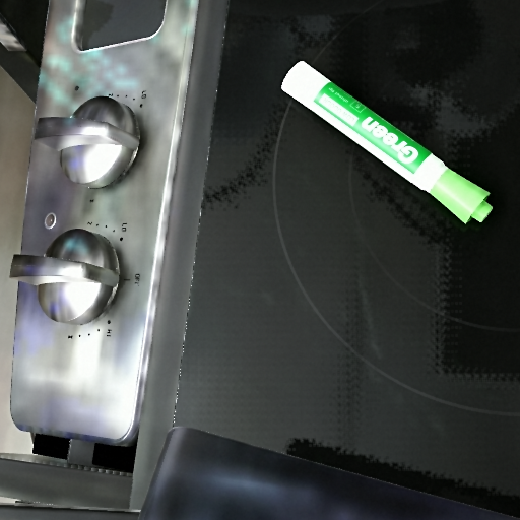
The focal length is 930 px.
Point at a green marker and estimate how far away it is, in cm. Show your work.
Location: (313, 93)
Endpoints: (288, 72), (437, 179)
Span in the image = sqrt((437 - 288)^2 + (179 - 72)^2) = 183 px
Actual span ≈ 9.3 cm
Distance from the camera = focal length * actual span / span in the image = 930 * 9.3 / 183 = 47.3 cm
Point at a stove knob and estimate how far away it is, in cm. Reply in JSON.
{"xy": [100, 158], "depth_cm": 50.4}
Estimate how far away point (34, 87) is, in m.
1.153
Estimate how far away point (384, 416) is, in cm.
44.4
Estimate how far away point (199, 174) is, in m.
0.494
